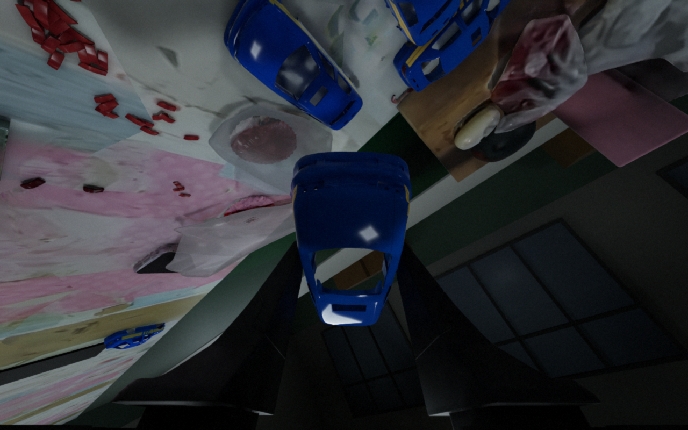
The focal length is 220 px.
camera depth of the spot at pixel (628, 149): 25.7 cm
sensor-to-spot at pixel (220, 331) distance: 139.7 cm
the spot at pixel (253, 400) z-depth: 7.2 cm
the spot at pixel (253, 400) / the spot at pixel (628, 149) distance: 43.6 cm
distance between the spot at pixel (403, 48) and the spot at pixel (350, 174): 21.9 cm
